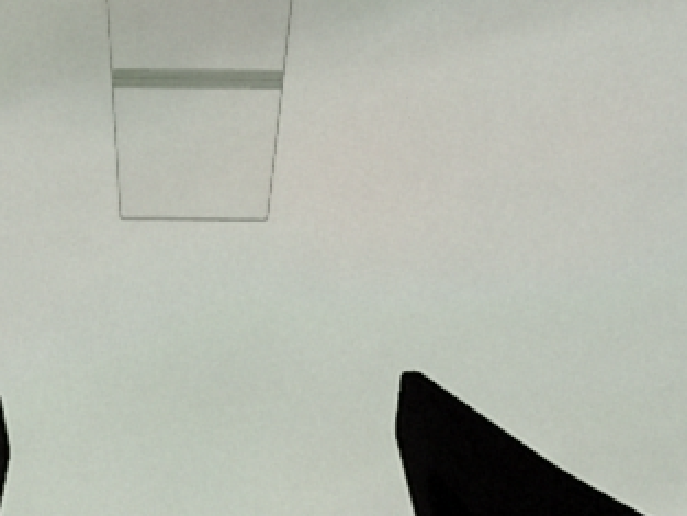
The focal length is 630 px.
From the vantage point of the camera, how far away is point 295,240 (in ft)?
0.74

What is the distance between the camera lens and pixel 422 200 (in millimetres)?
225

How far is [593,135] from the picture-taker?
0.22m

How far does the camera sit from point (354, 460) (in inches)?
12.48

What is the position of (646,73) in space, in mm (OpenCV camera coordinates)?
(85, -58, 210)

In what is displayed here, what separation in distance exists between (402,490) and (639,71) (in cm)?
21.8

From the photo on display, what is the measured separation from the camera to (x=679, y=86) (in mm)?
216

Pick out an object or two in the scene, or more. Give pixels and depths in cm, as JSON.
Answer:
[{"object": "long clear divider", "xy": [203, 53], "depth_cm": 16.7}]

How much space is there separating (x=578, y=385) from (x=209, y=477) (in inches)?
6.45

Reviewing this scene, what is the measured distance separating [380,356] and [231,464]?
9.2cm

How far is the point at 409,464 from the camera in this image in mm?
115

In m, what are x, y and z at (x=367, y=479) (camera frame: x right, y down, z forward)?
(0.004, 0.099, 0.329)

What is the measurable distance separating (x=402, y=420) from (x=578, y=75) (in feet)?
0.44

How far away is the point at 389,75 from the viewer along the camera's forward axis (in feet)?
0.63

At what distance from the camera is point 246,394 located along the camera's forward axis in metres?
0.28
